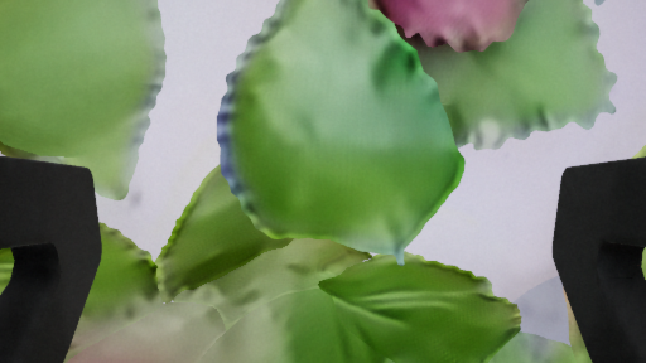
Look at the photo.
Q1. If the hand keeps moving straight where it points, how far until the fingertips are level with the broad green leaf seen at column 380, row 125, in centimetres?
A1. 6 centimetres.

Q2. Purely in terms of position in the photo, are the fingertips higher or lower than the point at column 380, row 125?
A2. The fingertips are lower in the photo.

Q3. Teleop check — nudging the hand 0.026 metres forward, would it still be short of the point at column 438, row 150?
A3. Yes

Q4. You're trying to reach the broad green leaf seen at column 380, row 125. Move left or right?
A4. Right, judging by the image.

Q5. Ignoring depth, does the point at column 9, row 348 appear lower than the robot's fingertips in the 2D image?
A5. Yes.

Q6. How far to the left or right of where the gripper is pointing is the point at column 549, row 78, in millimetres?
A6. 61 millimetres to the right, roughly.

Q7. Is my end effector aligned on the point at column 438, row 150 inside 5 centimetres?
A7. Yes

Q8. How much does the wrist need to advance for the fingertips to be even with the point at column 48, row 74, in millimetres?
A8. 33 millimetres in the pointing direction.

